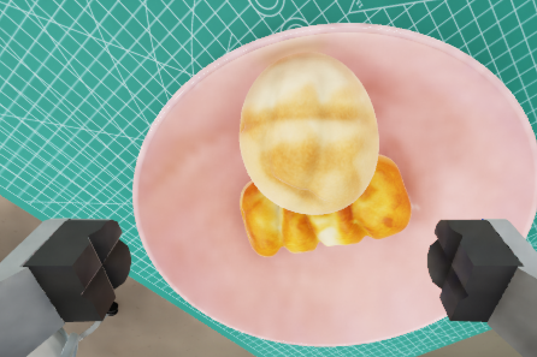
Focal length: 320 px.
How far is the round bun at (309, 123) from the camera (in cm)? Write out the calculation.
True size ≈ 7.9 cm
Endpoints: (309, 51), (309, 213)
Size in the image = 213 - 51 = 162 px
Distance = focal length × true size / size in the image = 320 × 7.9 / 162 = 15.6 cm
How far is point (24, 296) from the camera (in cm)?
6.3
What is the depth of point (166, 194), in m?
0.184
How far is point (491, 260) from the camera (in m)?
0.064
